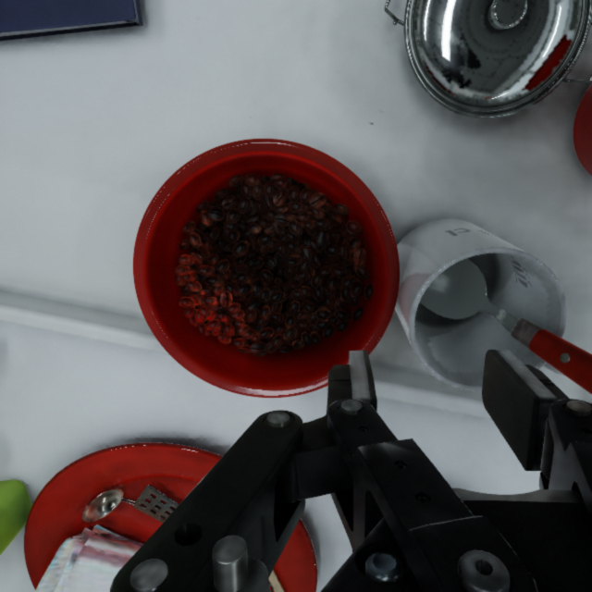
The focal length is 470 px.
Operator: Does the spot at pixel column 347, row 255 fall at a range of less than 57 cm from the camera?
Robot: Yes.
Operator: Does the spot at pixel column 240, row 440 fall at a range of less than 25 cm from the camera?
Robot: Yes.
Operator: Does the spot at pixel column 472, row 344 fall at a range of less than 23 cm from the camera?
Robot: No.
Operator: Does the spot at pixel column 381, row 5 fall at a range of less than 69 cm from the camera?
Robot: Yes.
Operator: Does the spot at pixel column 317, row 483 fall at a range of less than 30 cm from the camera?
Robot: Yes.
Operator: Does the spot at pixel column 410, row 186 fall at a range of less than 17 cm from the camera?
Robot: No.
